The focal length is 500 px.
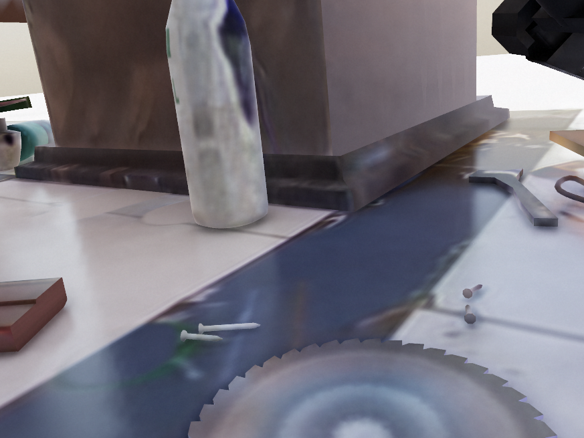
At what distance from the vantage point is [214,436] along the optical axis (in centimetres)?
17.0

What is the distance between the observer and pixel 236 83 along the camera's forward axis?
0.362 metres

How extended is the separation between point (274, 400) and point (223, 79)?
9.55 inches

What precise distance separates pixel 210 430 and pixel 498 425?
0.095 metres

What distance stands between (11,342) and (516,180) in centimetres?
38.3

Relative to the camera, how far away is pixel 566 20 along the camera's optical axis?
22.4 centimetres

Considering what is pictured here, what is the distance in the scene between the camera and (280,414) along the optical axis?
17.8 cm

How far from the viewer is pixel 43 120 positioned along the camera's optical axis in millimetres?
972

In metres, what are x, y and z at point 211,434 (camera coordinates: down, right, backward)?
(0.073, -0.027, -0.172)

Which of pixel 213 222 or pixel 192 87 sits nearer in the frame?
pixel 192 87

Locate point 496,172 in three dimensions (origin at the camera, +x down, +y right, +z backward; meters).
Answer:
(-0.043, 0.188, -0.455)

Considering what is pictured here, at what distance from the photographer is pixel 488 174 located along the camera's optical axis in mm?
453

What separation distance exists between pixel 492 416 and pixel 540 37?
225 millimetres

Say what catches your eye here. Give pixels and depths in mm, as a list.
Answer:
- bottle (228, 80): 358 mm
- spanner (536, 209): 346 mm

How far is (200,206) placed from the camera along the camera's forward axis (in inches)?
15.35

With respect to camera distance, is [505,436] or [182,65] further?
[182,65]

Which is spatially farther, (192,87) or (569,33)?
(192,87)

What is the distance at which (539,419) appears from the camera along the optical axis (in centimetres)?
16.3
